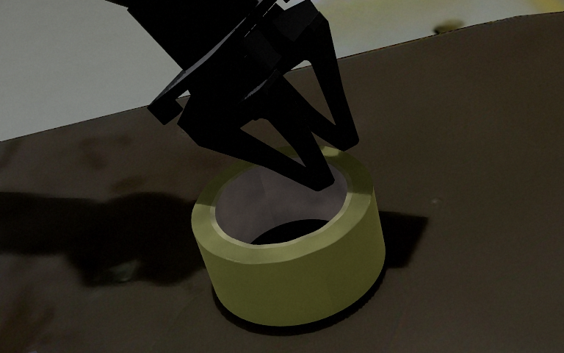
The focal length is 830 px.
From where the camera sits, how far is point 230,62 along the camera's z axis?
43.2 centimetres

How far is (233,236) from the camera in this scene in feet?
1.590

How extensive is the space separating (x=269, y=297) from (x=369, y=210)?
0.069 meters

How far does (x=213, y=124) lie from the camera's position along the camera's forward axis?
1.463ft

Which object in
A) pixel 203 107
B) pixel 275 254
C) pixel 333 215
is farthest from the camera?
pixel 333 215

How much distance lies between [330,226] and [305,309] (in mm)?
47

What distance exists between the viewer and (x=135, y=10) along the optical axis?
0.438 metres

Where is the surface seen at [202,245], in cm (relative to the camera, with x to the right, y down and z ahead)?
(-4.2, 3.7, 43.6)

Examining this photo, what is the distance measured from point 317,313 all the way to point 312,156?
0.085 m

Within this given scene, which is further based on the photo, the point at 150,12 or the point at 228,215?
the point at 228,215

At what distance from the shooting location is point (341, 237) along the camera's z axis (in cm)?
41.7

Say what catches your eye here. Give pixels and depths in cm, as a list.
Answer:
- yellowish tape roll (353, 253): 42.8 cm

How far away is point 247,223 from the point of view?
1.625 ft

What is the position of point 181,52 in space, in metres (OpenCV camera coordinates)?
(-0.054, -0.066, 0.442)

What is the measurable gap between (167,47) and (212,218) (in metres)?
0.096

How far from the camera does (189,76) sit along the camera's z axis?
418 millimetres

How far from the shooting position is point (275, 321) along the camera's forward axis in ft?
1.441
